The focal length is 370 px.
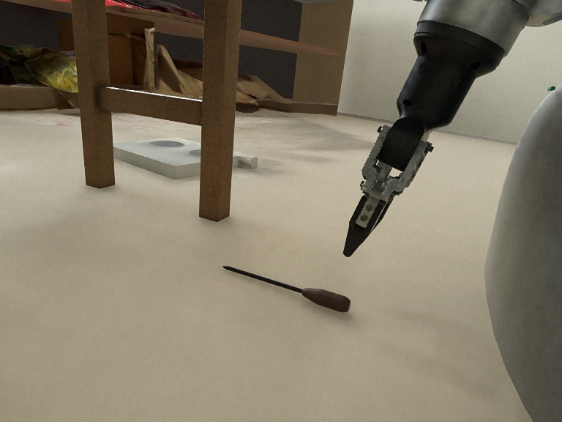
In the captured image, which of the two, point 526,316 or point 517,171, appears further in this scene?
point 517,171

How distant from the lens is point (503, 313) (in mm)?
252

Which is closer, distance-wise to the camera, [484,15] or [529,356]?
[529,356]

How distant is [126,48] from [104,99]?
4.061ft

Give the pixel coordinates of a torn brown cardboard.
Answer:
[171,78]

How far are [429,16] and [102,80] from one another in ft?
1.75

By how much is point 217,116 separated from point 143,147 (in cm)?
44.8

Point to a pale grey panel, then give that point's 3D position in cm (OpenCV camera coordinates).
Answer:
[167, 157], at (-25.2, -12.0, 81.9)

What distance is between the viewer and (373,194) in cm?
29.8

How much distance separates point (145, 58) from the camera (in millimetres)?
1721

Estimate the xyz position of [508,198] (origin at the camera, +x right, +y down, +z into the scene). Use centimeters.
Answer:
(18.5, -1.0, 29.9)

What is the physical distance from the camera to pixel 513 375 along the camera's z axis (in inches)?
8.71

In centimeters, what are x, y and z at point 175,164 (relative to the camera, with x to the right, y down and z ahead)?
(-22.0, -9.6, 76.2)

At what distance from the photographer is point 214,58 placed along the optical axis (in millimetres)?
492

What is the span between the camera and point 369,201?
0.31 meters

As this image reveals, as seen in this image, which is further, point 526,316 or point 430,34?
point 430,34

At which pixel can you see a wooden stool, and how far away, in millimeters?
(216, 83), 501 millimeters

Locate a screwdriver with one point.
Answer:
[332, 302]

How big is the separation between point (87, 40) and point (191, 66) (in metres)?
1.51

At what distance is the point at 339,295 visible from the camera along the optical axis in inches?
14.61

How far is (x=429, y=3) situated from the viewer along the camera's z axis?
0.28m
